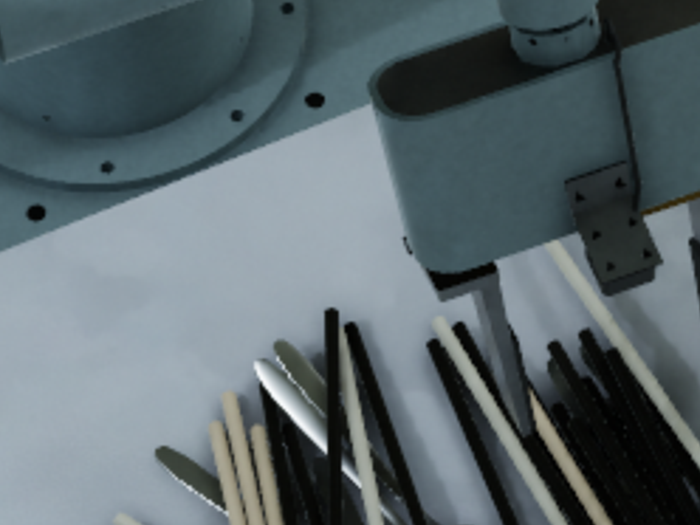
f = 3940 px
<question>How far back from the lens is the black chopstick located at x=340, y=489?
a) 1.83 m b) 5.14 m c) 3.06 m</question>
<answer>a</answer>
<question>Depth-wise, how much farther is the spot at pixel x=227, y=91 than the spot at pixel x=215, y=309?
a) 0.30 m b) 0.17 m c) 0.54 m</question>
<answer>c</answer>
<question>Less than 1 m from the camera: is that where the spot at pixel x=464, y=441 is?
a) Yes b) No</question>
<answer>b</answer>
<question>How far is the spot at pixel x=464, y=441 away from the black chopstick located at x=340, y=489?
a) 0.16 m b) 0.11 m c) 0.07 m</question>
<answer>c</answer>
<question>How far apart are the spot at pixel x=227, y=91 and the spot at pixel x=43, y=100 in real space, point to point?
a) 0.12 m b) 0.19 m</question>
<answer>a</answer>
